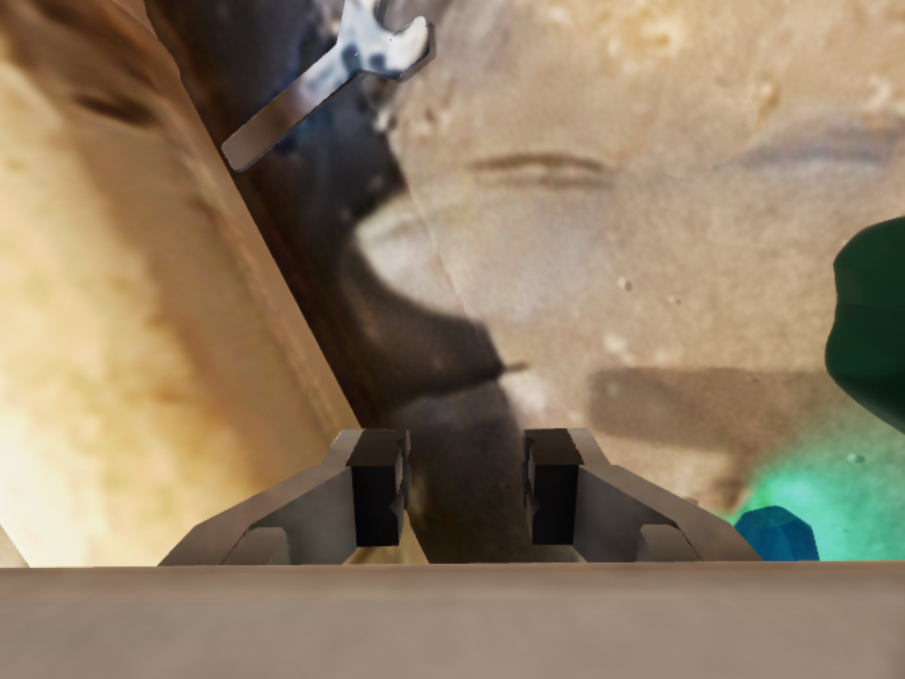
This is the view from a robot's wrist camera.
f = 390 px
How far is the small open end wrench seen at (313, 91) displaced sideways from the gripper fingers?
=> The lateral offset of the small open end wrench seen at (313, 91) from the gripper fingertips is 7 centimeters to the left.
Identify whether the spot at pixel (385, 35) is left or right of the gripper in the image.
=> To center on the spot at pixel (385, 35), the arm must translate left.
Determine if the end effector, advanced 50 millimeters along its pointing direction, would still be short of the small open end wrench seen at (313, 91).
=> yes
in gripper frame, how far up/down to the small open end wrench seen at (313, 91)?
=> The up/down move of the end effector in its own frame that lines it up with the small open end wrench seen at (313, 91) is 11 centimeters up.
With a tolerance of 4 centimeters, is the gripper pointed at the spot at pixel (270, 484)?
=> no
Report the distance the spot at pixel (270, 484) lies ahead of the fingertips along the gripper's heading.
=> Along the tool axis, the spot at pixel (270, 484) sits beyond the tool tip by 2 centimeters.
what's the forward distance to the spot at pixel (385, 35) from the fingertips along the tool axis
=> The gripper's remaining advance to be level with the spot at pixel (385, 35) is 11 centimeters.
